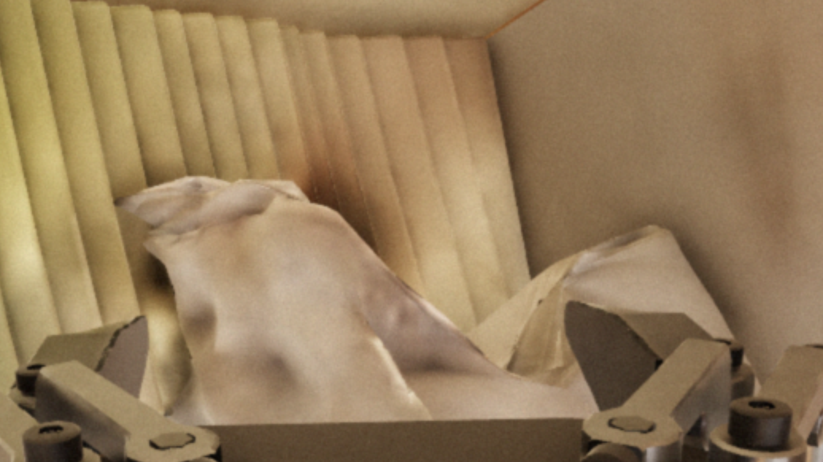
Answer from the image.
> What's the sideways correction so the jaws line up with the surface at 383,151?
Right 0.016 metres.
> Is the surface at 747,297 right of the gripper or left of it?
(a) right
(b) left
(a) right
> wrist cam: the surface at 383,151 above or below the jaws' center line, how far
Up 0.016 metres.
> Quick sanity check: is the surface at 496,164 closer than 0.3 metres to the end effector tips?
(a) Yes
(b) No
(a) Yes
